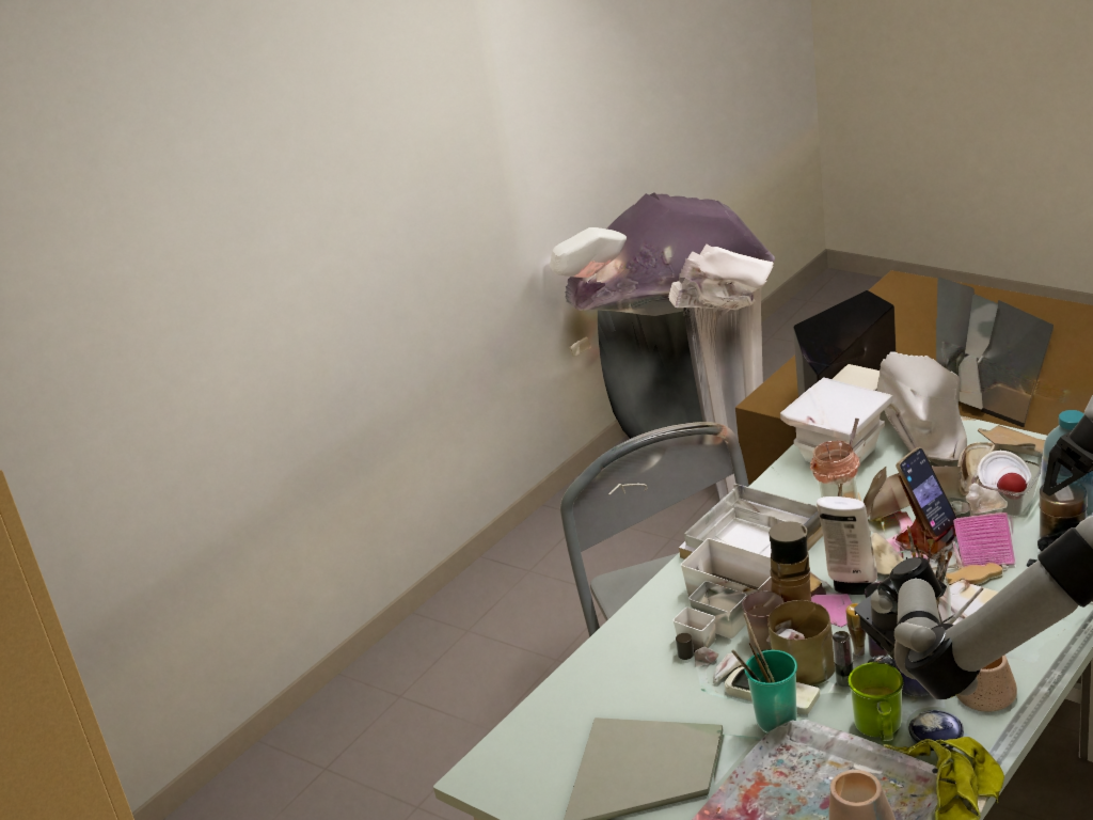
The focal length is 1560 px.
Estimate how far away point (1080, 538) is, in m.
1.998
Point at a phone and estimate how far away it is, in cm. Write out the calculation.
Position in the image: (928, 503)
Edge pixels: (907, 453), (945, 530)
Apparent size = sqrt((945 - 907)^2 + (530 - 453)^2) = 86 px
Real size: about 16.6 cm
Distance = focal length * real size / apparent size = 1560 * 16.6 / 86 = 301.1 cm
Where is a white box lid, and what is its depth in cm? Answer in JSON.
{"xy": [825, 411], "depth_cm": 323.3}
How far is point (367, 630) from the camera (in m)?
4.252
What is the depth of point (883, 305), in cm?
366.5
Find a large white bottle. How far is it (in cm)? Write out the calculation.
Position in the image: (836, 511)
Edge pixels: (825, 548), (870, 541)
Apparent size = sqrt((870 - 825)^2 + (548 - 541)^2) = 46 px
Real size: about 8.6 cm
Distance = focal length * real size / apparent size = 1560 * 8.6 / 46 = 291.7 cm
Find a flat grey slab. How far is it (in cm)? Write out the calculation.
Position in the image: (639, 768)
Edge pixels: (579, 768), (712, 775)
Apparent size = sqrt((712 - 579)^2 + (775 - 768)^2) = 133 px
Real size: about 22.3 cm
Distance = focal length * real size / apparent size = 1560 * 22.3 / 133 = 261.6 cm
